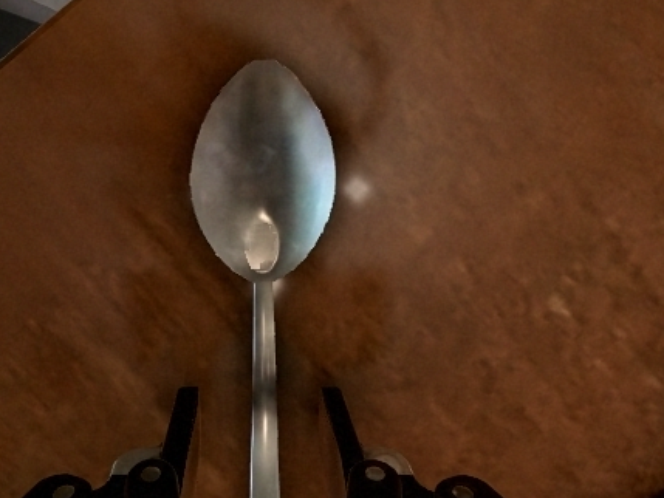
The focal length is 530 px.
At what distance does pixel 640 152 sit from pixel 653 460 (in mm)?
106

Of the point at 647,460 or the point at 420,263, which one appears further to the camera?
the point at 647,460

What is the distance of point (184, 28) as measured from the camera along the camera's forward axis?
14.7cm

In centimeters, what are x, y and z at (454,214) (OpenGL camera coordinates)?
(3.7, 1.2, -17.6)

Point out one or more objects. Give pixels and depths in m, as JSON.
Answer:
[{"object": "silver spoon", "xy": [270, 110], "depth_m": 0.145}]

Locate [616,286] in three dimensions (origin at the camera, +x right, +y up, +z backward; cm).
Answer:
(8.9, -1.0, -19.1)

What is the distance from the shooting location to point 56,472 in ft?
0.59

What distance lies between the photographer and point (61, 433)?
0.581ft

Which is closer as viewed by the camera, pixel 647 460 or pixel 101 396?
pixel 101 396

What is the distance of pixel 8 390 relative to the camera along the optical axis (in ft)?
0.56

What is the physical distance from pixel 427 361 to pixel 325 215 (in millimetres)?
63

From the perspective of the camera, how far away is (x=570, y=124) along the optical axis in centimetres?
17.4

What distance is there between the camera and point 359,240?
6.85 inches

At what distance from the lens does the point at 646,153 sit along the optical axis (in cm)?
18.0

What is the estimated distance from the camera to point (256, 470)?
17.5cm

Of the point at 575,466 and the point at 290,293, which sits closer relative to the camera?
the point at 290,293

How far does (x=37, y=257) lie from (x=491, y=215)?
14.5cm

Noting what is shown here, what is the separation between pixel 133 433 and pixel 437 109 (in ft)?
0.48
